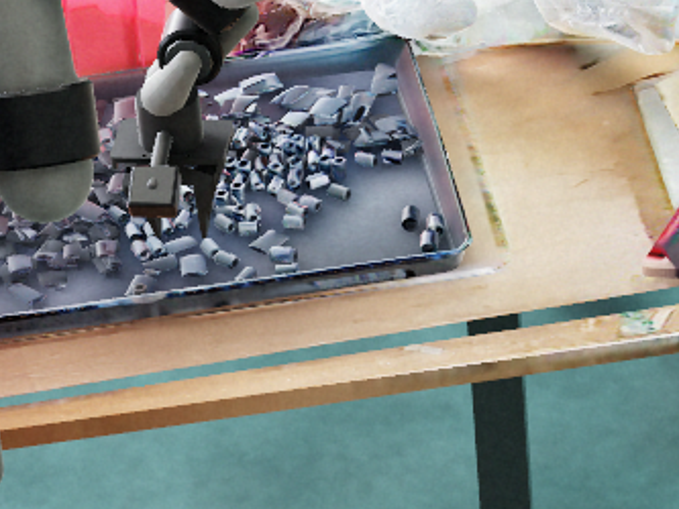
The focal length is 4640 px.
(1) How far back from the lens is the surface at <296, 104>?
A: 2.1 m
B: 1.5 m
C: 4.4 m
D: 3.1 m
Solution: C: 4.4 m
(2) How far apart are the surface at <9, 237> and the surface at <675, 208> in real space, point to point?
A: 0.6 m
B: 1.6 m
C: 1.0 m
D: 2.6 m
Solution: A: 0.6 m
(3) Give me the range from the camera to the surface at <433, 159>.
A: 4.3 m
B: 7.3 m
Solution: A: 4.3 m
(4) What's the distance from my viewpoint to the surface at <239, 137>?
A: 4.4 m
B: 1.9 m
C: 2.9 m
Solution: A: 4.4 m
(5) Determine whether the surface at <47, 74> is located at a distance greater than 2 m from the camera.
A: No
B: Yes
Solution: B: Yes
